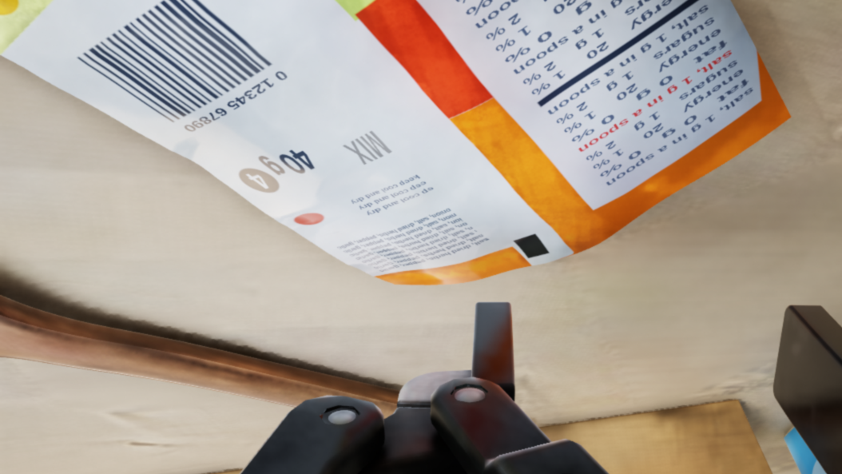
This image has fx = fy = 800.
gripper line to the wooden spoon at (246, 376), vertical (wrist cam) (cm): down 4.8
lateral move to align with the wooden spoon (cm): left 11.0
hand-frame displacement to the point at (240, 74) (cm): left 8.1, up 5.4, forward 0.9
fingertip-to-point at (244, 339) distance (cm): 14.3
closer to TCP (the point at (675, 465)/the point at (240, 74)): point at (240, 74)
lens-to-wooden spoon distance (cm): 25.5
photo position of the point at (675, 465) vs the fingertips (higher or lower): lower
